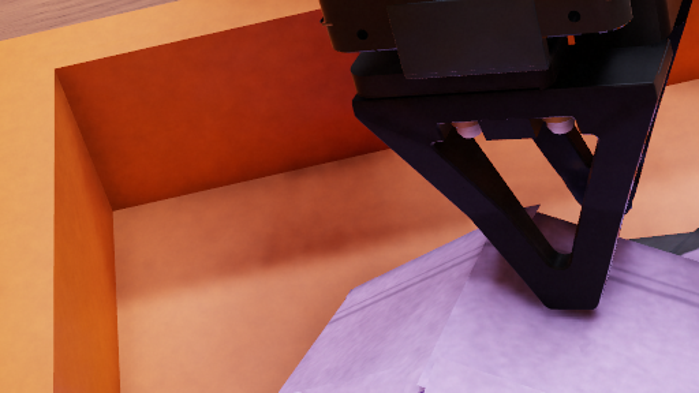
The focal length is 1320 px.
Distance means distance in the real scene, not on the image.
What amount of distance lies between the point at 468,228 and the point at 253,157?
0.08 meters

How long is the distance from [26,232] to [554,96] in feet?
0.55

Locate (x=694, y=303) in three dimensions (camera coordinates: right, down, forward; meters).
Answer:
(0.090, 0.028, 0.343)

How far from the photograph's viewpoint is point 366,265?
43.4 cm

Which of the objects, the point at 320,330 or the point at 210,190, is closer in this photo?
the point at 320,330

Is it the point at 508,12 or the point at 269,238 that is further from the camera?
the point at 269,238

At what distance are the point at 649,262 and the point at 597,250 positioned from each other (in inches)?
1.83

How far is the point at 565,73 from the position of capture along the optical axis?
0.913ft

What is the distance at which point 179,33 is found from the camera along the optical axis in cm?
42.7

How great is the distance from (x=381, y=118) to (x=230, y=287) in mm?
157

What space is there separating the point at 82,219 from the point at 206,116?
59mm

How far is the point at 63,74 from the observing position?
426mm

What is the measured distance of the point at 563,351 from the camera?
32.4 centimetres

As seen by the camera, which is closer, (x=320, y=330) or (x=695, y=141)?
(x=320, y=330)

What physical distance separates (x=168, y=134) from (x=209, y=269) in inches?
1.92

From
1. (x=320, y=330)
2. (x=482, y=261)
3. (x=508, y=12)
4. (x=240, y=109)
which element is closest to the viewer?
(x=508, y=12)

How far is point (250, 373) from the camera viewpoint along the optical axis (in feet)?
1.35

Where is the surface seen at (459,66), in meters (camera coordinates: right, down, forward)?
(0.022, -0.027, 0.269)

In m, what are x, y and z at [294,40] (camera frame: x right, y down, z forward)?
(-0.018, -0.051, 0.431)

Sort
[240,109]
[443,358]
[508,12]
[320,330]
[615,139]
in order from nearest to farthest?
1. [508,12]
2. [615,139]
3. [443,358]
4. [320,330]
5. [240,109]

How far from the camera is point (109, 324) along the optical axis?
1.379 feet

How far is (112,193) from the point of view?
1.526 ft

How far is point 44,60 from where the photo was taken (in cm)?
42.8
